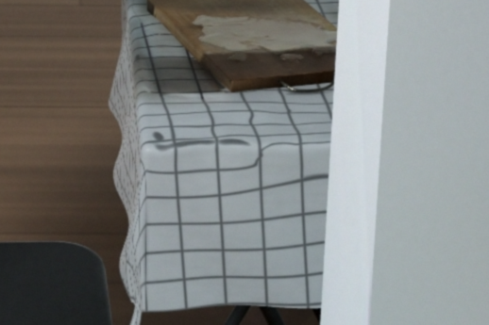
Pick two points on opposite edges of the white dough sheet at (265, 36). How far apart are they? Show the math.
Actual size: about 16.5 cm
Edge pixels: (202, 30), (332, 43)
Apparent size = sqrt((332 - 202)^2 + (43 - 30)^2) = 131 px
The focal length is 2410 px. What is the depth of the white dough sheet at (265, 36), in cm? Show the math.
Depth = focal length * actual size / apparent size = 2410 * 16.5 / 131 = 303.5 cm
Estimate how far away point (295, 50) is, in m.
2.988
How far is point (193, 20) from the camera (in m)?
3.077
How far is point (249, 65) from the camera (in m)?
2.941
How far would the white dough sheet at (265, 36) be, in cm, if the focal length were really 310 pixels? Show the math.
Depth = focal length * actual size / apparent size = 310 * 16.5 / 131 = 39.0 cm
